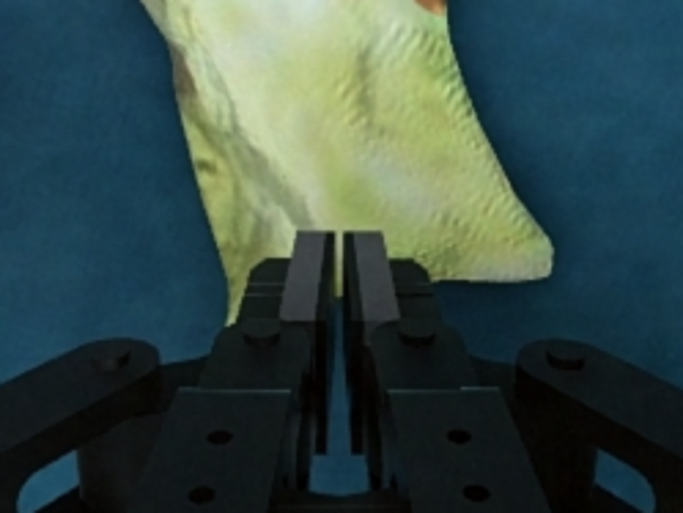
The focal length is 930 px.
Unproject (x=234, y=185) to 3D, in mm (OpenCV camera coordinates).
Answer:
(-28, -19, 248)

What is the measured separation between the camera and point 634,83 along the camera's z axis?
0.25 meters

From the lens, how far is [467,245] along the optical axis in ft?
0.80

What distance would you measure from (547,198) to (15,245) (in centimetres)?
14.9

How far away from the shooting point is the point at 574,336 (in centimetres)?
26.8

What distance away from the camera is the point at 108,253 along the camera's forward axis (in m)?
0.26

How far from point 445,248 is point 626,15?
0.08m

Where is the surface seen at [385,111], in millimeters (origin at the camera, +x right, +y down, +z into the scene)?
(11, -34, 223)

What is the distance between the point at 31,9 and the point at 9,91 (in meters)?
0.02

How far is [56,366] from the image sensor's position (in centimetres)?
11.3

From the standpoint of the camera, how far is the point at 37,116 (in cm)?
25.2

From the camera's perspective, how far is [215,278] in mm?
264

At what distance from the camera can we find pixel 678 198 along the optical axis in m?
0.26

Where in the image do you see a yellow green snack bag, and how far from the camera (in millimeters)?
[316, 83], 214 millimeters
